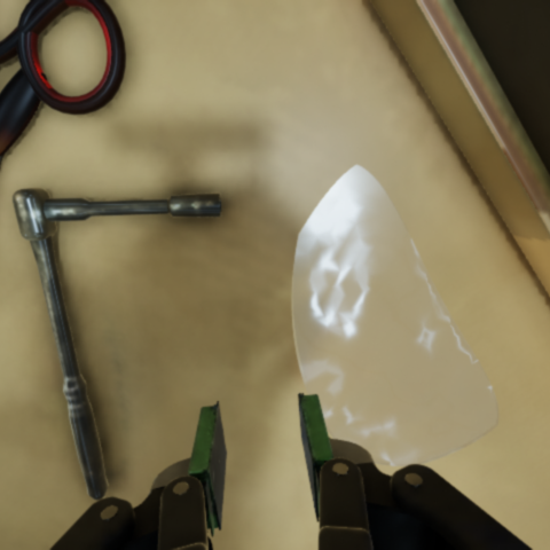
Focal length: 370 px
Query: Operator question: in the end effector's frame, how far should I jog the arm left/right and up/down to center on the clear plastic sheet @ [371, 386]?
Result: 7.0 centimetres to the right, then 2.8 centimetres down
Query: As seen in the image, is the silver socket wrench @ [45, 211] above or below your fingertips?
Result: above
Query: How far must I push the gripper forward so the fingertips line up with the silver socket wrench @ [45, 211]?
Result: 6.7 centimetres
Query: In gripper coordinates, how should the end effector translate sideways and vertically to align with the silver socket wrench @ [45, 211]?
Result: 11.1 centimetres to the left, then 8.0 centimetres up
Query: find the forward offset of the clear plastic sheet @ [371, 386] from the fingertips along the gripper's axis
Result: 7.0 centimetres
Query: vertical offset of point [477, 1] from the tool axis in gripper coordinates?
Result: 16.2 centimetres up
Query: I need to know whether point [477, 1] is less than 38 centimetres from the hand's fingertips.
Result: yes
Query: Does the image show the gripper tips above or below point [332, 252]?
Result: below
